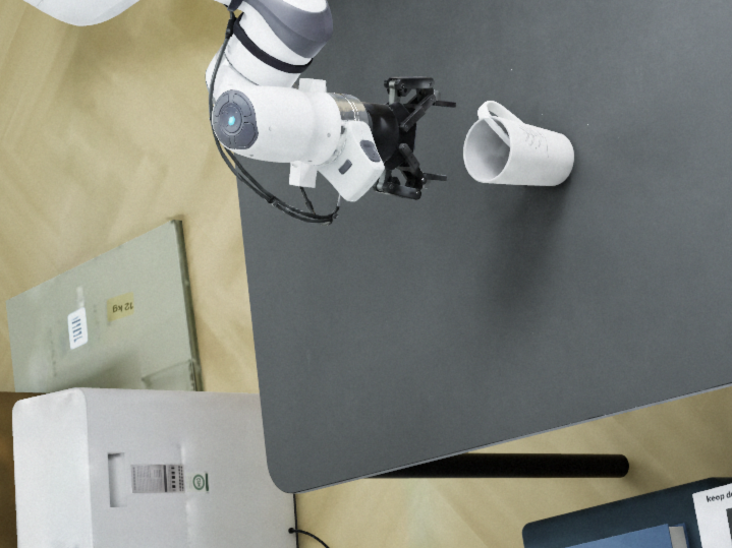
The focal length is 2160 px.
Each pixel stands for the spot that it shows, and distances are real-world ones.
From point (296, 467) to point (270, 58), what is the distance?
2.750 ft

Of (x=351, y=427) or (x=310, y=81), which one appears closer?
(x=310, y=81)

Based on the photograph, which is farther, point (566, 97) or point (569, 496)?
point (569, 496)

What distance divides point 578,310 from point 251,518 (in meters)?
1.55

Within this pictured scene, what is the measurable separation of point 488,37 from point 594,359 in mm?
478

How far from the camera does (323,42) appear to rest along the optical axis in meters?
2.50

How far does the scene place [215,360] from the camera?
4.48 meters

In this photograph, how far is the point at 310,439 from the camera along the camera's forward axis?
312.5 cm

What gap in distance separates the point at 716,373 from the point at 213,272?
80.31 inches

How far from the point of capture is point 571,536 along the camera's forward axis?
10.199ft

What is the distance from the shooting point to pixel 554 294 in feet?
9.18

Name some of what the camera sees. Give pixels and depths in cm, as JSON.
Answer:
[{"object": "white mug", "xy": [546, 163], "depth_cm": 274.6}, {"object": "white box", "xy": [107, 507], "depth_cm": 394.8}]

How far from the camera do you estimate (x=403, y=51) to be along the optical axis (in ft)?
9.95

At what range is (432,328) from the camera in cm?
295.8

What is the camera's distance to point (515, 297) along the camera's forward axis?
284.8cm

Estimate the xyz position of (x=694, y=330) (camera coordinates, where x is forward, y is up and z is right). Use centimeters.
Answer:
(262.8, -6.9, 40.0)

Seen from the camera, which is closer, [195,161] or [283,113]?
[283,113]

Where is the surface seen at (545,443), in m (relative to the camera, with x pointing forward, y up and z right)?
(3.797, -0.298, 0.314)
